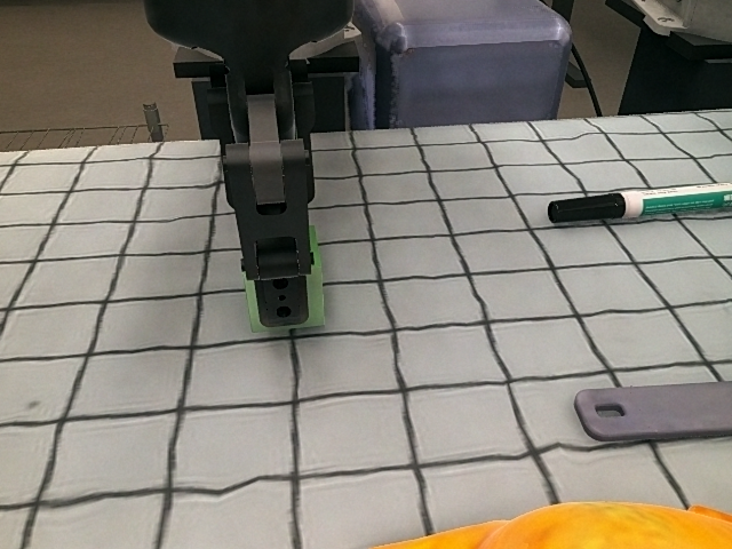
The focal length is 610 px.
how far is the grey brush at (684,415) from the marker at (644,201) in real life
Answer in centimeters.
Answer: 16.0 cm.
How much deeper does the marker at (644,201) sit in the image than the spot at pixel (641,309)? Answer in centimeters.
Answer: 5.8 cm.
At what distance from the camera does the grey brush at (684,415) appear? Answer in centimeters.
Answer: 25.2 cm.
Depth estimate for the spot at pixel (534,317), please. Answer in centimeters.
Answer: 30.7 cm.
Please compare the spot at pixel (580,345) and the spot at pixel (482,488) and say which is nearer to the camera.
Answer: The spot at pixel (482,488).
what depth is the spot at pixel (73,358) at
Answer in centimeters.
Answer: 28.5 cm.
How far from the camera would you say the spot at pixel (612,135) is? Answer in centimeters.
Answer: 46.1 cm.
